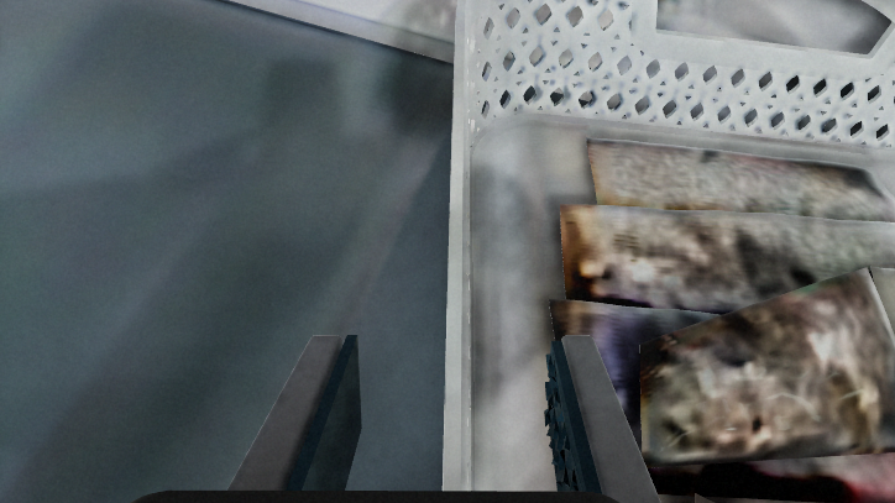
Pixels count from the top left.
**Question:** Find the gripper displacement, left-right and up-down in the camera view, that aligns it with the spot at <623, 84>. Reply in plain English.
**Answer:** Needs 6.6 cm to the right and 4.0 cm up to point at the spot at <623, 84>.

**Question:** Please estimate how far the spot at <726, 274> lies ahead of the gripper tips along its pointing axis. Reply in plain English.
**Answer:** Something like 9.3 cm.

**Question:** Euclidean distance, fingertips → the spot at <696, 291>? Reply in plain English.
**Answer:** I'd put it at 11.8 cm.

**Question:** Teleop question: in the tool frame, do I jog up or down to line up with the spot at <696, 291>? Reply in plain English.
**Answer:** In the gripper frame, the vertical direction toward the spot at <696, 291> is down.

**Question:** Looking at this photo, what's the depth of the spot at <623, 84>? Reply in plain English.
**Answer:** Close to 27.3 cm.

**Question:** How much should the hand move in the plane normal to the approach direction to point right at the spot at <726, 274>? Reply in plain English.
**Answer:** To line the gripper up with the spot at <726, 274> in its own frame, it should move 8.9 cm to the right and 1.7 cm down.

